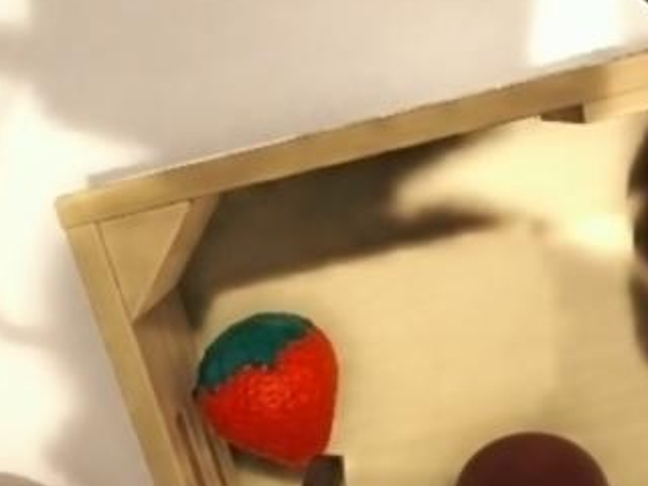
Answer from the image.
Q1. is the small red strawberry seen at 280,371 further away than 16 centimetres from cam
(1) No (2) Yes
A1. (2)

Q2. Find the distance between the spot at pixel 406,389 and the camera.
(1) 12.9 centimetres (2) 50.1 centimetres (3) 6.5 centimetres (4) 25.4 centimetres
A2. (4)

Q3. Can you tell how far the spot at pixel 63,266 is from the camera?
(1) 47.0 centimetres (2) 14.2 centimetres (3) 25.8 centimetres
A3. (3)

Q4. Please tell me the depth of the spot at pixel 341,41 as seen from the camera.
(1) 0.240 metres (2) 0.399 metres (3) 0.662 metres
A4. (1)

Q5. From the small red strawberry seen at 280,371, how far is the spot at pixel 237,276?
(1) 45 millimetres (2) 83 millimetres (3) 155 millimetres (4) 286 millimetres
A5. (1)

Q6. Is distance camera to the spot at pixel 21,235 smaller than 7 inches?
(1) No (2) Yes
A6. (1)

